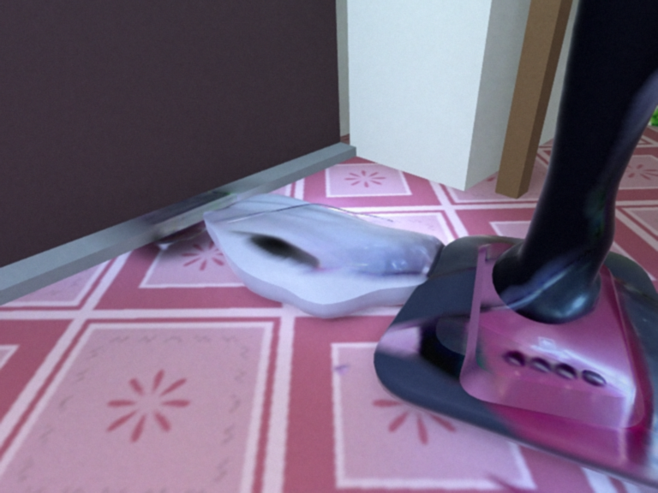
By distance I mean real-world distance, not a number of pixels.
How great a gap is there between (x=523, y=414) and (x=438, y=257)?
0.21 m

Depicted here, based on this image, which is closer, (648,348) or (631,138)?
(631,138)

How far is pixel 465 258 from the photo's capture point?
19.14 inches

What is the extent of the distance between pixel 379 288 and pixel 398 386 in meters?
0.13

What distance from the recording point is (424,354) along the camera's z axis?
37.0cm

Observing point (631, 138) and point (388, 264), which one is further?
point (388, 264)

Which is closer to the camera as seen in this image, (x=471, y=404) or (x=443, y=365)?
(x=471, y=404)

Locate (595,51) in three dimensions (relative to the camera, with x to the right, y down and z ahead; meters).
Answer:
(0.190, -0.139, 0.298)

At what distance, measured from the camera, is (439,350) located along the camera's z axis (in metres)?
0.37

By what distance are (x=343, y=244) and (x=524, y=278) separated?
19.8 centimetres

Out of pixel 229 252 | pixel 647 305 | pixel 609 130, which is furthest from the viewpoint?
pixel 229 252

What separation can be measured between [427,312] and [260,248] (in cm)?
21.1

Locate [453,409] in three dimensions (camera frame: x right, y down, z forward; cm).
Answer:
(10.0, 13.0, 33.3)

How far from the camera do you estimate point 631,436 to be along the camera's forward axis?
0.30 meters

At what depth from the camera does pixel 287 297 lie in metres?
0.48

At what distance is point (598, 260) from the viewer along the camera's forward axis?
37.9 cm

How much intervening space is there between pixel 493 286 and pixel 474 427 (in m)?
0.15

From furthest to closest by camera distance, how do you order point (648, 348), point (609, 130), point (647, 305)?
point (647, 305) → point (648, 348) → point (609, 130)

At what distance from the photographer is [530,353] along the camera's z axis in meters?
0.35

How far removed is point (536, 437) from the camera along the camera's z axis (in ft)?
1.02

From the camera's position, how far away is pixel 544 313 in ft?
1.25

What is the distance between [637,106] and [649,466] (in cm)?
25.2

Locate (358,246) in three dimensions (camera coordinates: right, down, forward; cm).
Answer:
(3.5, -0.1, 49.2)
